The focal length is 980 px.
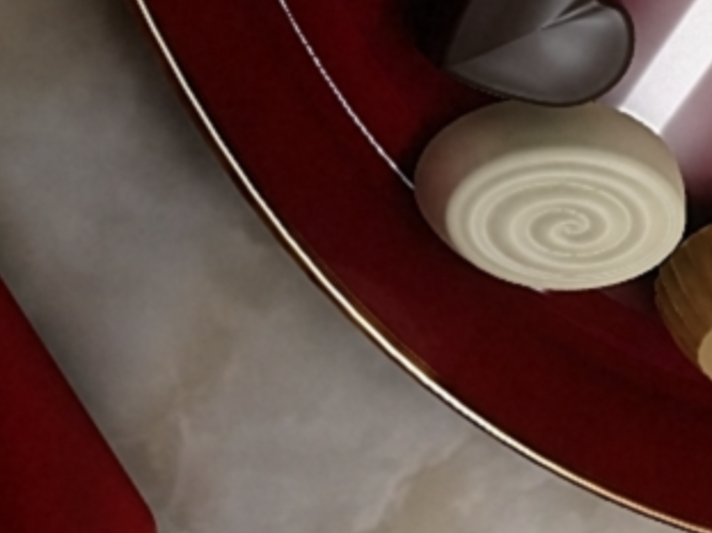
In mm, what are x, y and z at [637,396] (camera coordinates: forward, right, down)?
(163, 46, 22)

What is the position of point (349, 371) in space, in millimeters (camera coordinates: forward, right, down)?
(168, -1, 18)

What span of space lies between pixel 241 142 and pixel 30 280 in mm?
57

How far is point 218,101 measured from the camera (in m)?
0.115

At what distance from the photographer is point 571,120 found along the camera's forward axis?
13.7 centimetres

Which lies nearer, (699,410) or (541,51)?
(541,51)

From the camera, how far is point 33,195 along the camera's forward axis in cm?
14.8

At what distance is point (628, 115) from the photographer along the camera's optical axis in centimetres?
14.3

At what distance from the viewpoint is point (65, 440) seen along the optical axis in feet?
0.506

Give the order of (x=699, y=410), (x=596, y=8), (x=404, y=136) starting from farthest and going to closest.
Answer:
(x=699, y=410), (x=404, y=136), (x=596, y=8)

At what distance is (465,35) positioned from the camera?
0.124 meters

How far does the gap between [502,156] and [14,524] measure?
83 millimetres

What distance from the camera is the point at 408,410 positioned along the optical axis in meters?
0.173

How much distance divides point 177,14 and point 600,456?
0.291ft

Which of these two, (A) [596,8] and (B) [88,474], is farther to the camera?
(B) [88,474]

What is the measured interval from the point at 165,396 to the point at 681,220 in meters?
0.088

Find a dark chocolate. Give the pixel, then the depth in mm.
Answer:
(486, 17), 122 mm

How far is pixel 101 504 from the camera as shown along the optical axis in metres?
0.159
